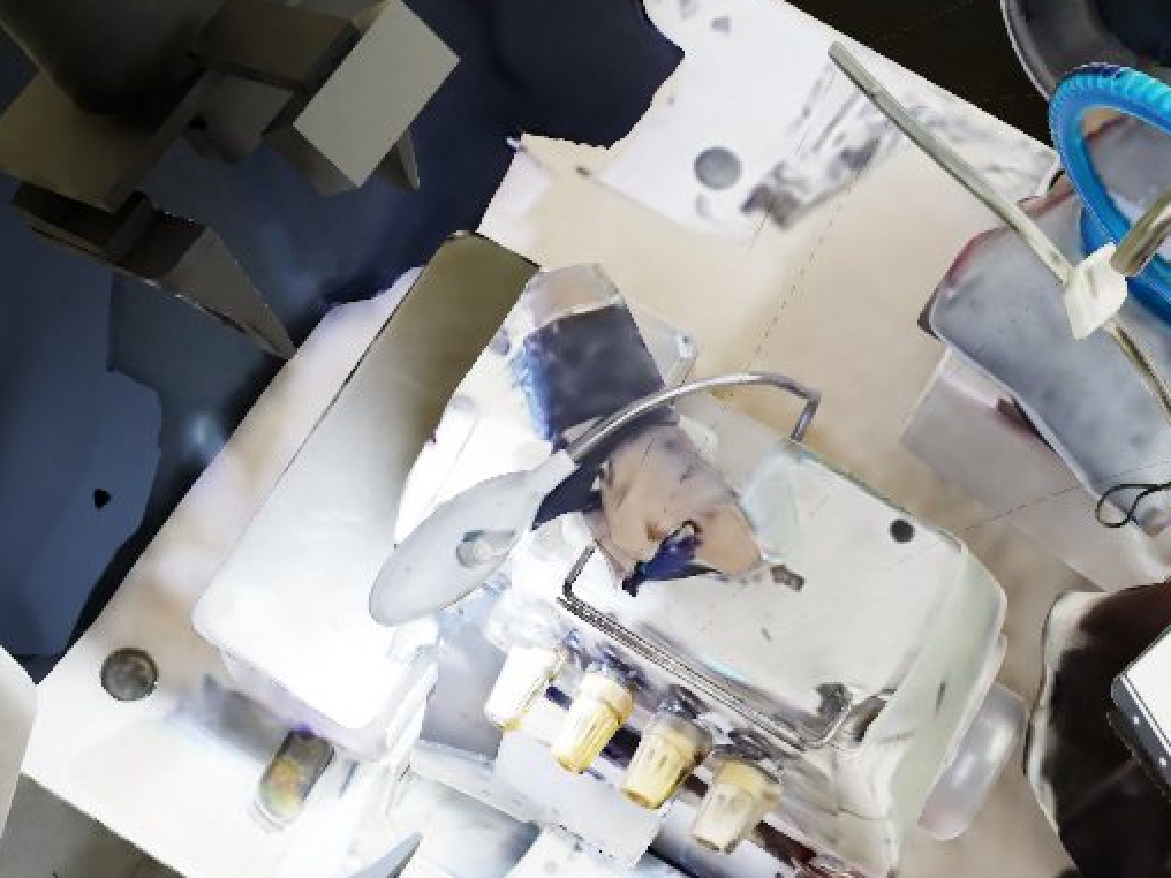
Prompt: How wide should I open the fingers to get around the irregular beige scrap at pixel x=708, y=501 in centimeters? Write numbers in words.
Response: five centimetres

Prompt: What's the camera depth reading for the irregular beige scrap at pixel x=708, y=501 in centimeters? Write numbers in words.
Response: seventy-one centimetres

